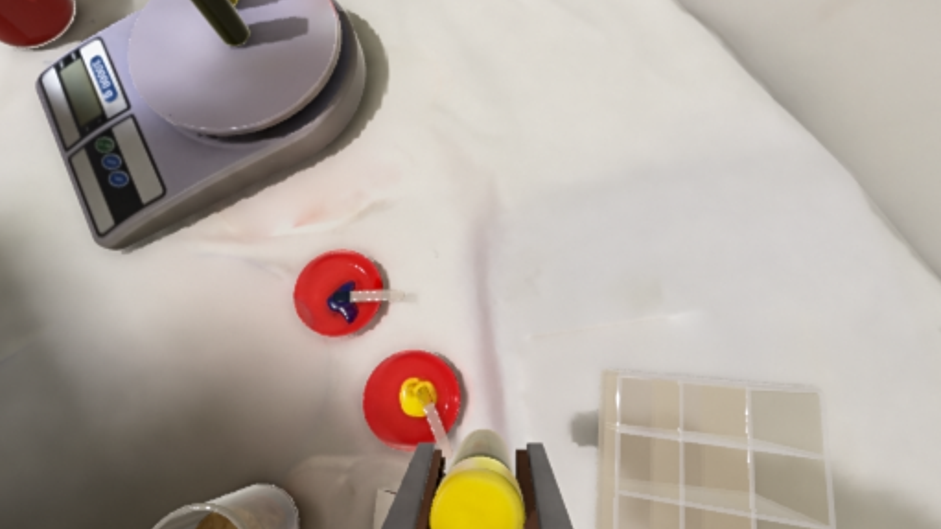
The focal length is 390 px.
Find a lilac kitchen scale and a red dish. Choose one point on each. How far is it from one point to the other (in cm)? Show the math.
Lilac kitchen scale: pixel (199, 111), depth: about 25.4 cm
Red dish: pixel (330, 273), depth: about 26.9 cm
Gap in the image plane: about 13.1 cm
Depth gap = 26.9 - 25.4 = 1.5 cm
Total distance = sqrt(gap in the image plane^2 + depth gap^2) = sqrt(13.1^2 + 1.5^2) = 13.2 cm
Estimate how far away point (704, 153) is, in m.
0.291
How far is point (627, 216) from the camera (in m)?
0.274
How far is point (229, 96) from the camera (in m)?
0.256
